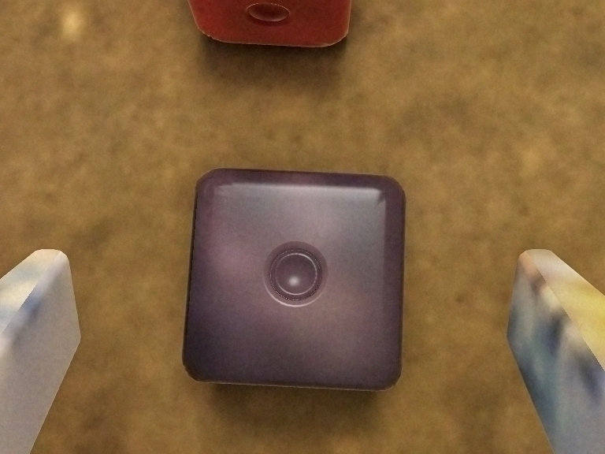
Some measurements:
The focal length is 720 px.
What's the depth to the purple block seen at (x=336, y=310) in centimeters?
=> About 11.5 cm.
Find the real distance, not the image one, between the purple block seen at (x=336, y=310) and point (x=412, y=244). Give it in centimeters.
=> Roughly 4.3 cm in a straight line.
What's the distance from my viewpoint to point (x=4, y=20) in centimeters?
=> About 16.4 cm.
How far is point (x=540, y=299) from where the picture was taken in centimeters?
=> Roughly 9.8 cm.
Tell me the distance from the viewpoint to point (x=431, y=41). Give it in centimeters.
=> It's roughly 16.1 cm from the lens.
